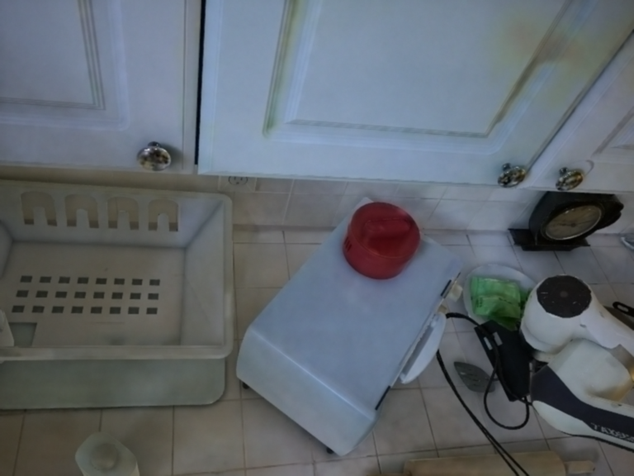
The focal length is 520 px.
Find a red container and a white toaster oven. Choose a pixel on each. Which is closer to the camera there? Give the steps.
Red container: at (368, 236), depth ~ 83.0 cm
White toaster oven: at (303, 349), depth ~ 75.2 cm
Compare the depths: 75.2 < 83.0
Closer: white toaster oven
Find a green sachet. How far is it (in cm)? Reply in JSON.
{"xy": [492, 300], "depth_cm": 107.9}
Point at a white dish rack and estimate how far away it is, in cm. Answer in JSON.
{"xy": [100, 254], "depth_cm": 98.0}
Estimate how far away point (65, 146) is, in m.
0.482
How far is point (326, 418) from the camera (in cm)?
77.1
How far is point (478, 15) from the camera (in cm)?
43.1
